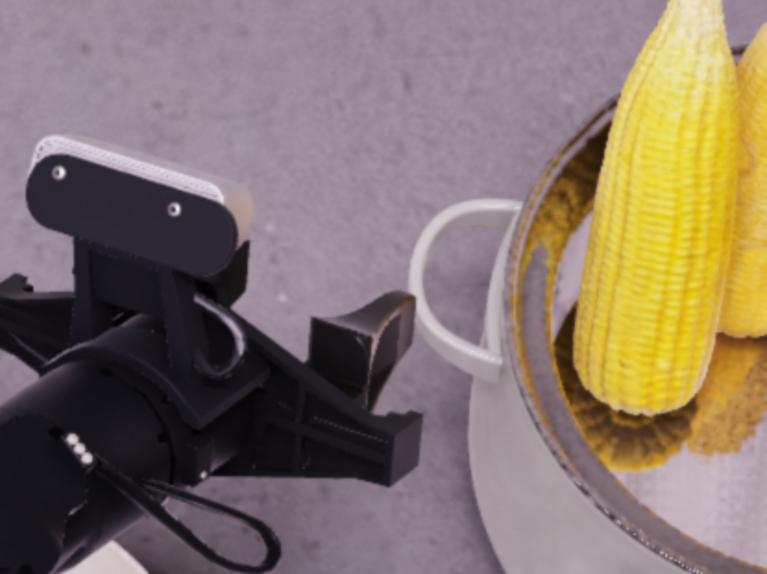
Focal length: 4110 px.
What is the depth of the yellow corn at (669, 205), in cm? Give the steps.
Real size ≈ 5.2 cm
Endpoints: (595, 194), (733, 216)
Size in the image = √((733 − 595)² + (216 − 194)²) = 140 px
Depth = focal length × real size ÷ size in the image = 4110 × 5.2 ÷ 140 = 152.7 cm
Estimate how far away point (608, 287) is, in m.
1.547
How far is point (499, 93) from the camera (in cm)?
172.3
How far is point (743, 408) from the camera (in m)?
1.598
